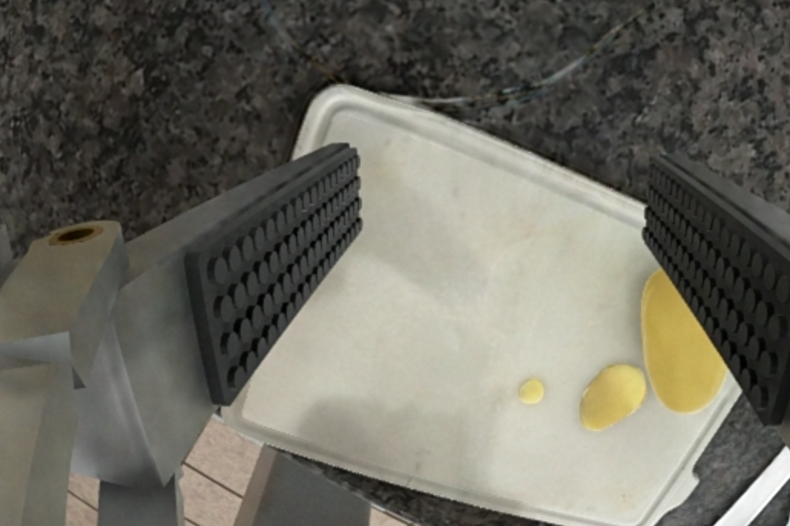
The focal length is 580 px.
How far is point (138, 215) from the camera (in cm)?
33.9
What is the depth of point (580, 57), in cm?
32.8
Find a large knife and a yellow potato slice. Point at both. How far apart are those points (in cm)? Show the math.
Large knife: at (753, 502), depth ≈ 46.8 cm
Yellow potato slice: at (600, 413), depth ≈ 40.8 cm
Offset across the image ≈ 20.0 cm
Depth offset = 46.8 − 40.8 = 6.0 cm
Total distance = √(offset across the image² + depth offset²) = √(20.0² + 6.0²) = 20.9 cm
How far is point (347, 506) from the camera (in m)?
0.65
